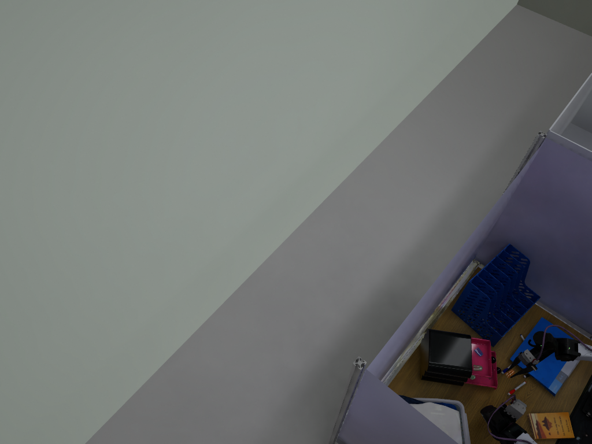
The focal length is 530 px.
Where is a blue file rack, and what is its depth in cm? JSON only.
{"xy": [481, 299], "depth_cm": 240.1}
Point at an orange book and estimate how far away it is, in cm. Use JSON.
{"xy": [547, 431], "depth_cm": 231.0}
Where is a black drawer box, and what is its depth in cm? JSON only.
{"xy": [448, 355], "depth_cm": 232.1}
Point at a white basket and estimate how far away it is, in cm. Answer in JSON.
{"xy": [465, 429], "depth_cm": 222.6}
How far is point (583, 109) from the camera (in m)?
3.28
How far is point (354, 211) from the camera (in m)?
3.90
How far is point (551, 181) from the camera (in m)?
2.17
